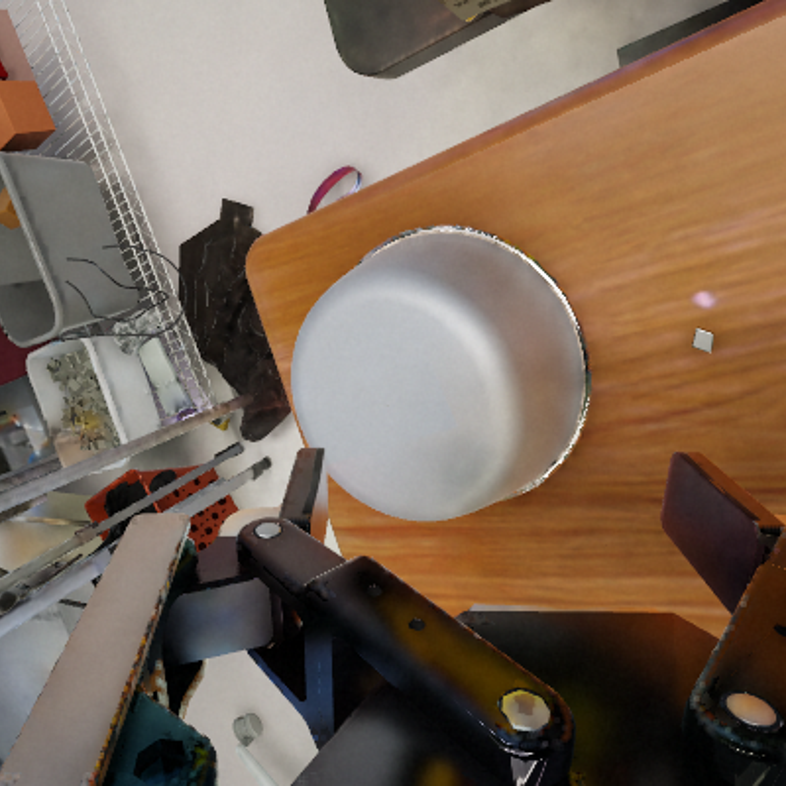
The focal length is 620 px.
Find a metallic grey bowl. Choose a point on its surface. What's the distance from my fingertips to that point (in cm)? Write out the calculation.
Where the fingertips would meet: at (486, 461), depth ≈ 17.1 cm
Metallic grey bowl: at (458, 346), depth ≈ 19.8 cm
Ahead = object depth - fingertip depth = 19.8 - 17.1 = 2.7 cm
Right of the fingertips ≈ -0.3 cm
Down from the fingertips ≈ -3.4 cm
Total distance = √(ahead² + right² + down²) = √(2.7² + (-0.3)² + (-3.4)²) = 4.4 cm
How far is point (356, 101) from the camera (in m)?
1.068
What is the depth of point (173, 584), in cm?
10.0
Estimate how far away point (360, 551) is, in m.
0.315
